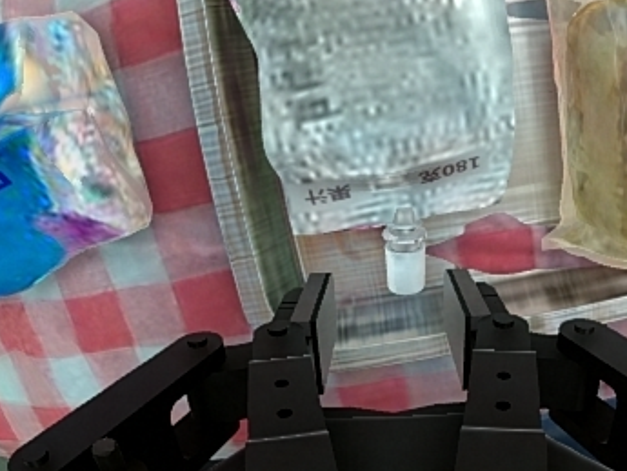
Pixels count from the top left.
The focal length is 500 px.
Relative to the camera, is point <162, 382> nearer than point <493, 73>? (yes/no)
Yes
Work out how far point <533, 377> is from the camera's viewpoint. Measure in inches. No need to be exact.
3 inches
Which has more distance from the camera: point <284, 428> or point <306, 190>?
Point <306, 190>
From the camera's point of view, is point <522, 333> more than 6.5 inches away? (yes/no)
No
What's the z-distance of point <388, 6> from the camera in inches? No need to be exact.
6 inches
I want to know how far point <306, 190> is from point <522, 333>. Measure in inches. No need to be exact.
4 inches
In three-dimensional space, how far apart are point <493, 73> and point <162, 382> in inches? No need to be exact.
5 inches
